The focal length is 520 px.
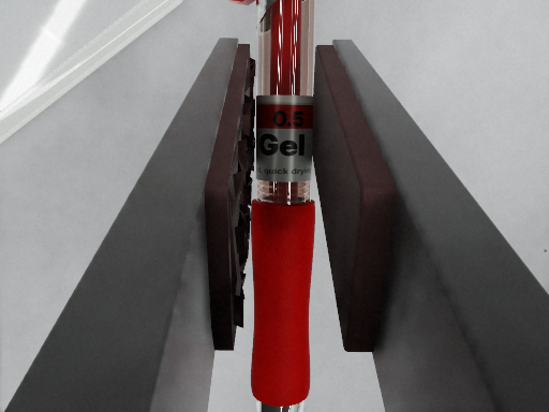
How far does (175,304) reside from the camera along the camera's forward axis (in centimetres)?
3.1

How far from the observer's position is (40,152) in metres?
0.156

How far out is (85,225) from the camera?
16.0cm

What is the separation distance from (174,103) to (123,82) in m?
0.016

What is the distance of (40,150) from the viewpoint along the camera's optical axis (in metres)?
0.156

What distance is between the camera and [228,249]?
0.047 metres

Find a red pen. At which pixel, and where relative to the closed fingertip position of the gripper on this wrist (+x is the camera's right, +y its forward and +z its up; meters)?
[295,215], offset (0.002, -0.004, -0.022)

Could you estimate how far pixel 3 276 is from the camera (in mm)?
163

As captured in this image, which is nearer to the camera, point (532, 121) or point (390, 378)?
point (390, 378)

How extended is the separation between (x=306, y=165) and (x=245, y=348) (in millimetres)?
91

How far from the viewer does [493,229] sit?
3.8 cm

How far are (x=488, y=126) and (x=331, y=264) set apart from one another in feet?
0.352

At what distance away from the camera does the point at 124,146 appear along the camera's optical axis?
0.155 meters

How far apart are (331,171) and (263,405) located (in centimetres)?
5.5

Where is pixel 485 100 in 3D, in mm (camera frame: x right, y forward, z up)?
(61, 150, 31)

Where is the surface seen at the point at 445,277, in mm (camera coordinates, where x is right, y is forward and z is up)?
(11, 33, -5)

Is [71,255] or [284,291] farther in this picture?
[71,255]
